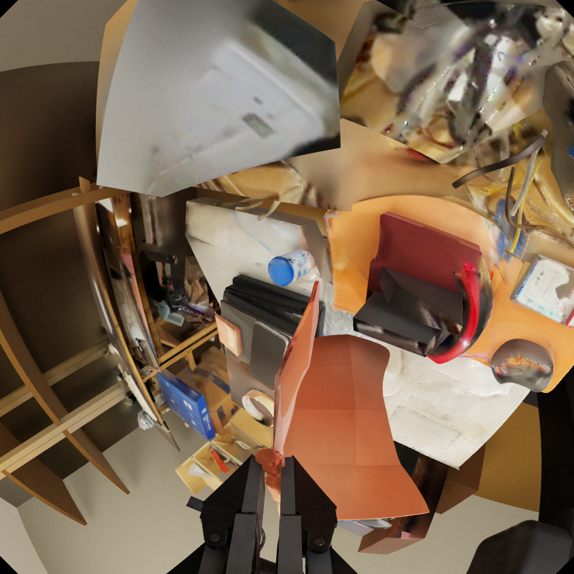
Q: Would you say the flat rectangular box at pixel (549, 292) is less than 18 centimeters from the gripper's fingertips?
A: no
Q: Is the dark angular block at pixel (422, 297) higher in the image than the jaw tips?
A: Yes.
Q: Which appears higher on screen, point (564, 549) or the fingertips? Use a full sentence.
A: The fingertips are higher in the image.
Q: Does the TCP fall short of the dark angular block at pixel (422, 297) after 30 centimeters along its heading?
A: no
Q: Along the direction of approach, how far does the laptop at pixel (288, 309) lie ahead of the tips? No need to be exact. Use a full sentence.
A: The forward distance from the fingertips along the tool axis to the laptop at pixel (288, 309) is 38 centimeters.
